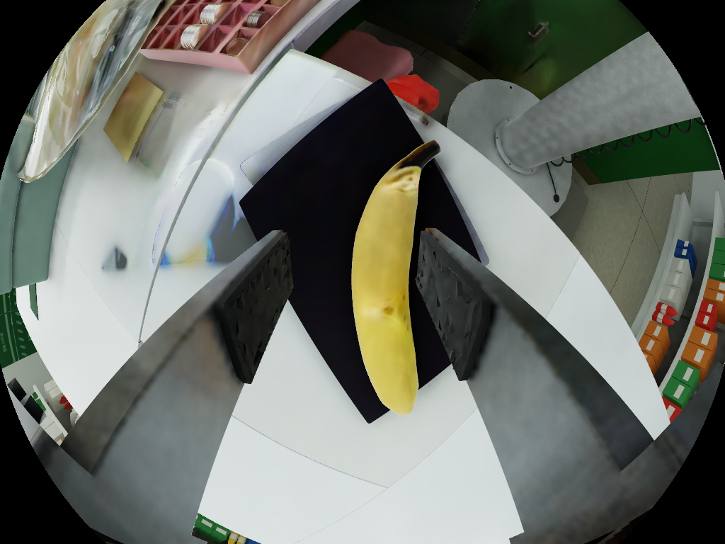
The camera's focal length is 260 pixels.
Determine the distance from the yellow note located at (x=138, y=95) to the surface at (x=457, y=65). [centimeters] Use a full sentence.
The actual distance between the yellow note located at (x=138, y=95) and the surface at (x=457, y=65) is close to 120.6 centimetres.
Depth of the coins located at (x=200, y=30) from the viewer in centimeters? Use a full sentence.
The coins located at (x=200, y=30) appears at a camera distance of 10.9 centimetres.
How far is the surface at (x=129, y=115) from me, looking through this camera in centimeters? Use a full sentence.
The distance between the lens and the surface at (x=129, y=115) is 14.7 centimetres.
What's the 3D distance the banana located at (x=389, y=321) to the coins located at (x=200, y=30) in centimeters? Use a full sentence.
The real-world distance between the banana located at (x=389, y=321) and the coins located at (x=200, y=30) is approximately 26.1 centimetres.
Estimate how far from the lens the yellow note located at (x=138, y=95) is. [centimeters] Use a full sentence.
Along the camera's viewing axis, the yellow note located at (x=138, y=95) is 14.4 centimetres out.
